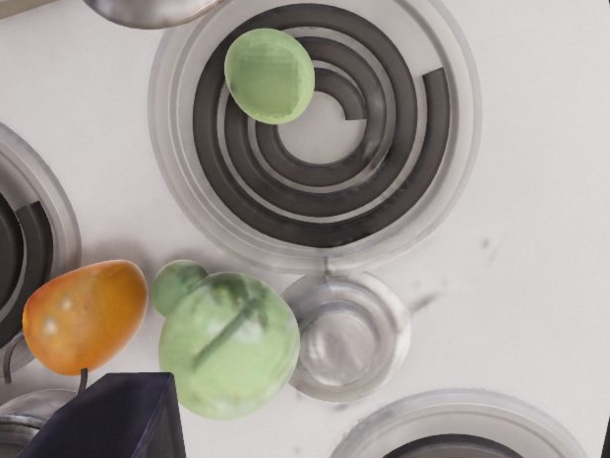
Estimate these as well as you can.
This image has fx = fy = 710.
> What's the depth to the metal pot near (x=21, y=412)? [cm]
About 29.1 cm
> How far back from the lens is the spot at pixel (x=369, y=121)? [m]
About 0.261 m
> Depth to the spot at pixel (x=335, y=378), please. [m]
About 0.290 m
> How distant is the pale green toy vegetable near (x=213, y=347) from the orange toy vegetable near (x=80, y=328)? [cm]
About 4.7 cm
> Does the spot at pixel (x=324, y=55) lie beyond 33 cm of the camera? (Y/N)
N
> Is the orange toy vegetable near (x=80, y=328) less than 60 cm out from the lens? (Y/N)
Y
